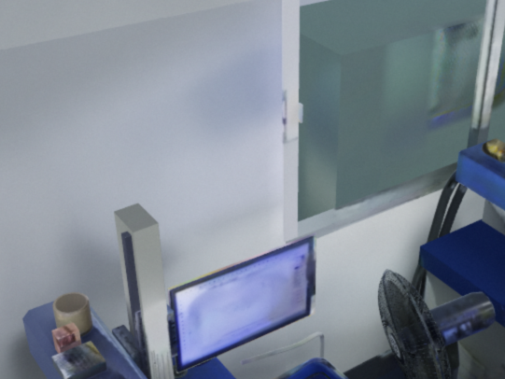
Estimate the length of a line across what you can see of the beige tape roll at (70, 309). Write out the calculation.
Real size ≈ 8.2 cm
Opposite edges: (55, 318), (90, 312)
Size in the image = sqrt((90 - 55)^2 + (318 - 312)^2) = 36 px
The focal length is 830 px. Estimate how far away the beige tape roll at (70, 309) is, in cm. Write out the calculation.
Distance from the camera = focal length * real size / size in the image = 830 * 8.2 / 36 = 189.1 cm
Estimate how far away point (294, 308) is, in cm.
231.9
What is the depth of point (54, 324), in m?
2.07
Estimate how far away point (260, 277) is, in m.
2.18
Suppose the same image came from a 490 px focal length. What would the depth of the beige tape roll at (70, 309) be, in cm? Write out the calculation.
Distance from the camera = focal length * real size / size in the image = 490 * 8.2 / 36 = 111.6 cm
